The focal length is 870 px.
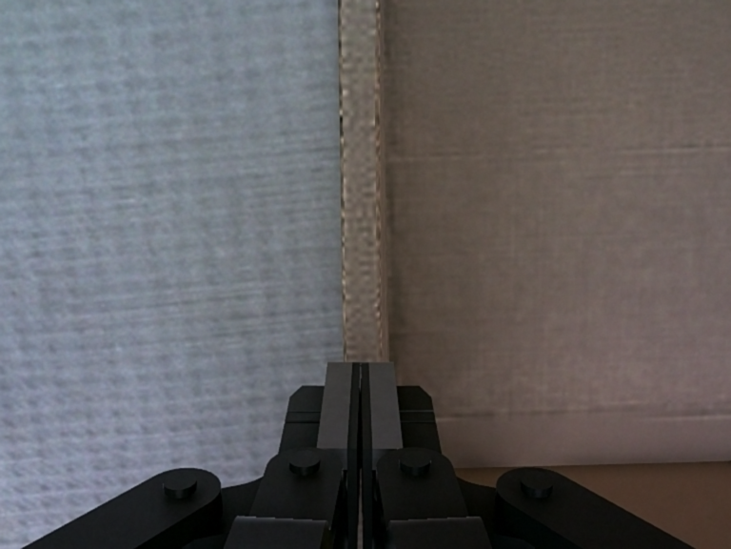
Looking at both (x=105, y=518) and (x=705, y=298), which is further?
(x=705, y=298)

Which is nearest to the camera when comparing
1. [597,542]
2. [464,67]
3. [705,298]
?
[597,542]

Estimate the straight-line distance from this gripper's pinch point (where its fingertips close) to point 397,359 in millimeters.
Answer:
188

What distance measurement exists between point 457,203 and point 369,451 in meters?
0.213

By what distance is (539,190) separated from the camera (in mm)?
344

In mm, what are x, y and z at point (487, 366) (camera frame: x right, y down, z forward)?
(51, 38, 363)

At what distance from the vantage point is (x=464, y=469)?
374mm

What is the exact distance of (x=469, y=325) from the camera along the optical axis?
0.359m

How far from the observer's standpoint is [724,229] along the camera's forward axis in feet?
1.145

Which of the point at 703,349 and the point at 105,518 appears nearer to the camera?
the point at 105,518

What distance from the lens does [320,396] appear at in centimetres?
17.0

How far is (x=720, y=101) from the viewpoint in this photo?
13.22 inches

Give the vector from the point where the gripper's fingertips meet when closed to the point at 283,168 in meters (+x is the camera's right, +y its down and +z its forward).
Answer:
(-0.031, -0.071, 0.169)

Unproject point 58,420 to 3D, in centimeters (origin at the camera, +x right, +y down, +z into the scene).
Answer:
(-13.0, 6.2, 37.1)

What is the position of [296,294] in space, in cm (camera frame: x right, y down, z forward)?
(-2.8, 0.8, 35.7)

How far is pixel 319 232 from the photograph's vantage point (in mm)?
351

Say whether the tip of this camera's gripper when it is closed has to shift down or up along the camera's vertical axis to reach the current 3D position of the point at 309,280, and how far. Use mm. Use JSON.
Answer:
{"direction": "up", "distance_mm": 27}

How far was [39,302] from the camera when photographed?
357 millimetres

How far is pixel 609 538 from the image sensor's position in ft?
0.391

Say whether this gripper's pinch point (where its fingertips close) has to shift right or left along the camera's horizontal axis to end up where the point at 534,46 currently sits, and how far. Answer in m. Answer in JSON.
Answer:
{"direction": "right", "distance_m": 0.065}

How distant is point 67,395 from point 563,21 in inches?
9.87

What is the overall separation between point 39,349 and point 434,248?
169 mm

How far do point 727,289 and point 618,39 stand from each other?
111 mm

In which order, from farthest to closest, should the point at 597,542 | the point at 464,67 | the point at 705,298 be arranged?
the point at 705,298, the point at 464,67, the point at 597,542

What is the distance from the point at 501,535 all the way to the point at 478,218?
8.99 inches

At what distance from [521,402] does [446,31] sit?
15.4 cm

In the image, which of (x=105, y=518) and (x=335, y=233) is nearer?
(x=105, y=518)
